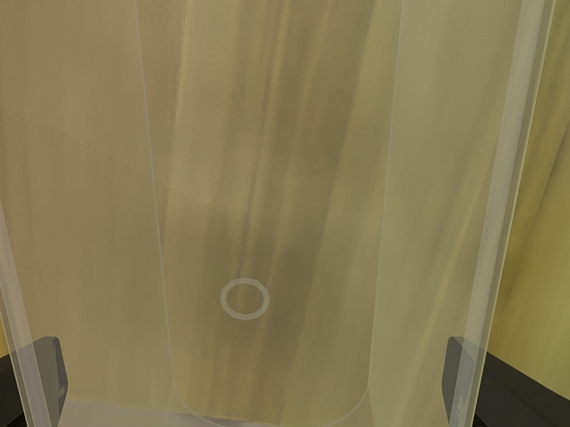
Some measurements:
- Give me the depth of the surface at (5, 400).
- 9.6 centimetres.
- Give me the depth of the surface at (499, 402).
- 9.1 centimetres.
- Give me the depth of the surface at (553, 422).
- 7.6 centimetres.
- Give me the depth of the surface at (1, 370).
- 9.7 centimetres.
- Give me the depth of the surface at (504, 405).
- 9.0 centimetres.
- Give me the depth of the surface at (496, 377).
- 9.3 centimetres.
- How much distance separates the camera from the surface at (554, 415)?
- 7.8 centimetres.
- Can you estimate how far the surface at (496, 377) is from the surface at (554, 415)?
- 1.5 centimetres.
